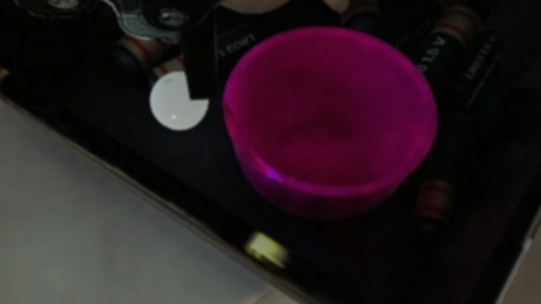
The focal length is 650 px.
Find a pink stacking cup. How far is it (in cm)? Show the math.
Position in the image: (349, 115)
Endpoints: (254, 188), (394, 48)
Size in the image = √((394 − 254)² + (188 − 48)²) = 198 px
Actual size ≈ 5.9 cm
Depth = focal length × actual size / size in the image = 650 × 5.9 / 198 = 19.4 cm
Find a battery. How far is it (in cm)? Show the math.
Position in the image: (447, 30)
Endpoints: (427, 36), (461, 58)
Size in the image = √((461 − 427)² + (58 − 36)²) = 40 px
Actual size ≈ 1.4 cm
Depth = focal length × actual size / size in the image = 650 × 1.4 / 40 = 22.7 cm
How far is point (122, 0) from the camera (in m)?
0.121
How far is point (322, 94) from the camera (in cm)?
21.4
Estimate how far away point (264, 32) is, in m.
0.245
